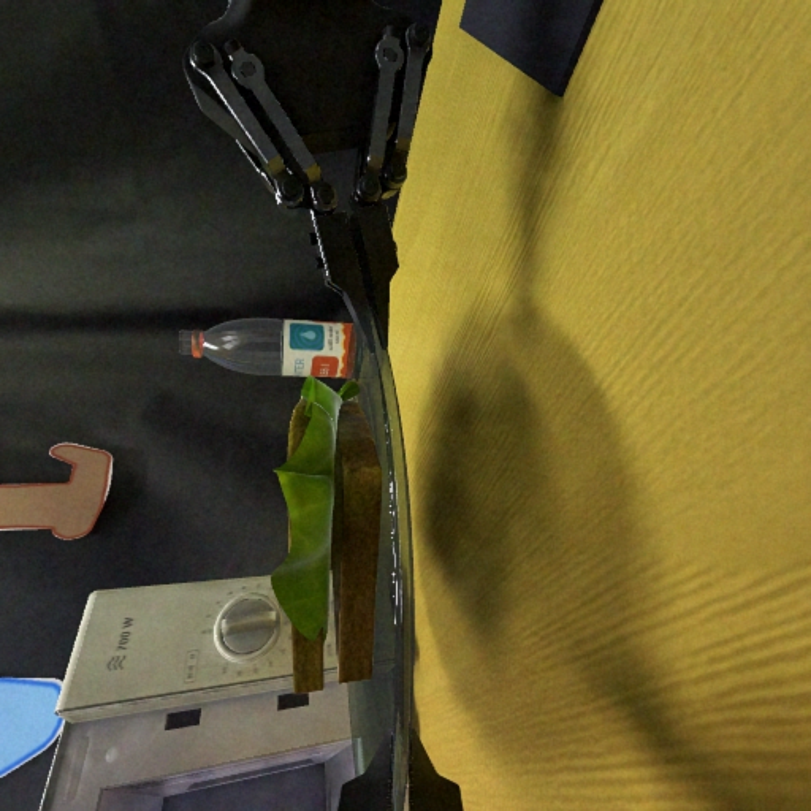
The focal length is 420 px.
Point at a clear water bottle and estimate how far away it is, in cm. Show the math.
Location: (249, 335)
Edge pixels: (264, 375), (266, 318)
Size in pixels = sqrt((266 - 264)**2 + (375 - 318)**2) = 57 px
Real size ~ 6.3 cm
Distance from the camera = focal length * real size / size in pixels = 420 * 6.3 / 57 = 46.4 cm
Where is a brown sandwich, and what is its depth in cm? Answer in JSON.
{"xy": [346, 461], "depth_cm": 18.2}
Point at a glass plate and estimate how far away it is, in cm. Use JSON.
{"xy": [396, 661], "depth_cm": 11.2}
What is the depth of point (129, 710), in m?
0.299
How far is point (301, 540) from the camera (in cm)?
16.1
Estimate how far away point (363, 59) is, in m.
0.160
